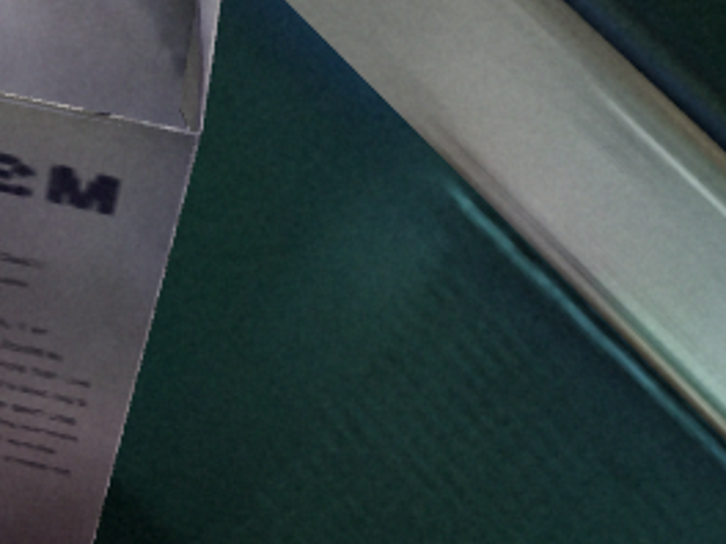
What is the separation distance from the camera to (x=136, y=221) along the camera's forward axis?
244mm

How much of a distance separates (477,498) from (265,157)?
0.085 metres

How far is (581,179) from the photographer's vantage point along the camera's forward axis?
45.9 cm

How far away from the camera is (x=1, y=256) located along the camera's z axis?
254 millimetres

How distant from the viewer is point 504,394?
1.398ft

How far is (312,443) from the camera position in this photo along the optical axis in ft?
1.349

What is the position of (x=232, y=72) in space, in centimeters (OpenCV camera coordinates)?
(-2.8, -4.3, 45.3)

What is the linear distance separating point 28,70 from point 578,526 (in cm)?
21.7

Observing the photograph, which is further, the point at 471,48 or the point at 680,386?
the point at 471,48

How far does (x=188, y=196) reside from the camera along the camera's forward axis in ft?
1.425

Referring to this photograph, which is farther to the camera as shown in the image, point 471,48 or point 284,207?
point 471,48

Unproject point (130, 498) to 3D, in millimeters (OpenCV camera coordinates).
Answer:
(-43, 42, 397)

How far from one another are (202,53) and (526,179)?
0.799 feet

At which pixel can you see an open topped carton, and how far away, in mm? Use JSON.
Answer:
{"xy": [15, 298], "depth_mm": 262}

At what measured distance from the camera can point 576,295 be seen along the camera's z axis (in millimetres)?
442

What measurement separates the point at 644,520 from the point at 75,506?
0.146 meters

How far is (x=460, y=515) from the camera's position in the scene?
41.0 cm
